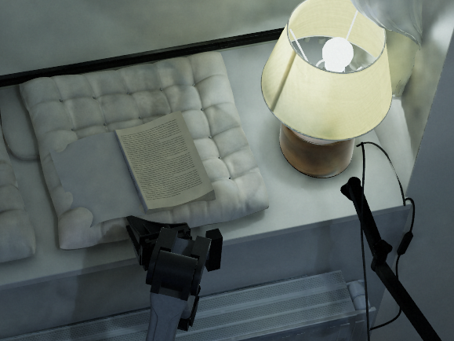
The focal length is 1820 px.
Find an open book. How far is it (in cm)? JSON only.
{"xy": [166, 152], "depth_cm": 362.2}
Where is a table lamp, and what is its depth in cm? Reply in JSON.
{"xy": [324, 103], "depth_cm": 347.6}
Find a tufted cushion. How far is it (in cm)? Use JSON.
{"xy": [211, 133], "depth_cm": 369.8}
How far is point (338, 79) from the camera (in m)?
3.433
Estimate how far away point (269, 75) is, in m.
3.565
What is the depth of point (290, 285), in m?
3.792
